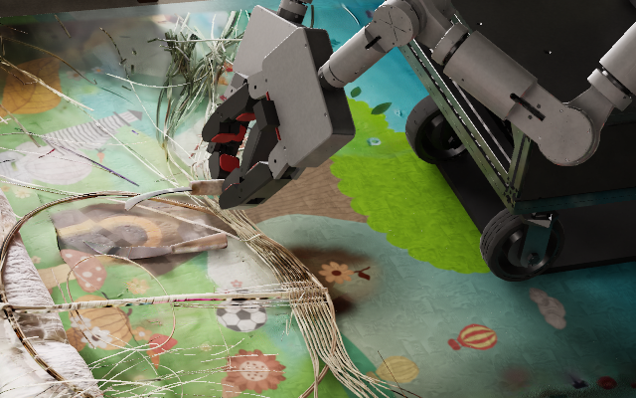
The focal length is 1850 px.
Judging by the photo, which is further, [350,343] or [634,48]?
[350,343]

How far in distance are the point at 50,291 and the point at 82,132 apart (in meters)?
0.431

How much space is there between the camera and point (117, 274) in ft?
9.694

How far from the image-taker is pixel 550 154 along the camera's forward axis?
97.34 inches

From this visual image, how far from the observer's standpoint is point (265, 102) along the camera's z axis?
8.735 ft

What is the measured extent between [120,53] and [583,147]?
4.099ft

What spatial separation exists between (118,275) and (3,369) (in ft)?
1.082

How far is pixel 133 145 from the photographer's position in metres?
3.234

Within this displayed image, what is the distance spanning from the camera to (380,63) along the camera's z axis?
3.547 meters

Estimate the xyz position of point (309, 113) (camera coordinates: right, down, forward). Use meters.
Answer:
(-0.012, -0.120, 2.604)

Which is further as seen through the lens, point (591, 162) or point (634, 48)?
point (591, 162)

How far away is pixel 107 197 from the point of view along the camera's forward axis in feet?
10.113

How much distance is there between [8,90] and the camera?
3319mm

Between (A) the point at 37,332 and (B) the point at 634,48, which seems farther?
(A) the point at 37,332

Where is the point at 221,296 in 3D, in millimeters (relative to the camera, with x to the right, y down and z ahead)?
(-152, 152, 2891)

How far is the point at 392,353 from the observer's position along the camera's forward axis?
9.474 ft

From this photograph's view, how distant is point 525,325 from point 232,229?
0.512m
